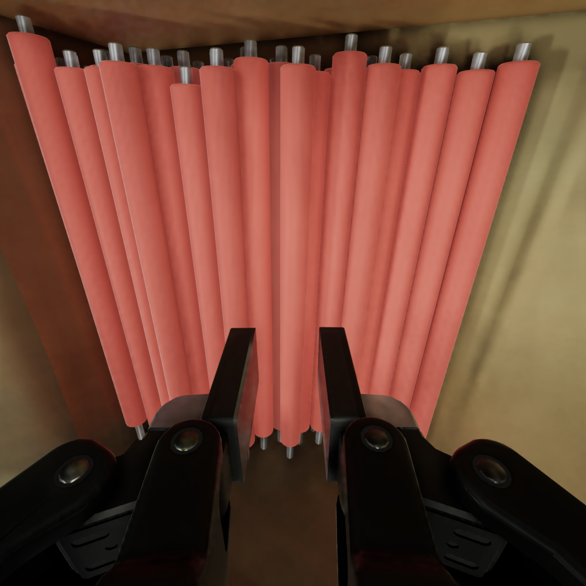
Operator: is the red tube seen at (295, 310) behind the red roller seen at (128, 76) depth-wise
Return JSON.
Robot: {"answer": true}
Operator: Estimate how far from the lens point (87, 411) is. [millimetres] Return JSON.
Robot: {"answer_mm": 209}
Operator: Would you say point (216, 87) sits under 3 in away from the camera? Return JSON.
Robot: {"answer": false}
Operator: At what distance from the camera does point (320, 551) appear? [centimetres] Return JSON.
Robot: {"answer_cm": 19.4}
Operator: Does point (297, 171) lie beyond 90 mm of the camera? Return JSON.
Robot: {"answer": true}
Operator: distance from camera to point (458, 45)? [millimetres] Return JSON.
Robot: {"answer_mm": 135}
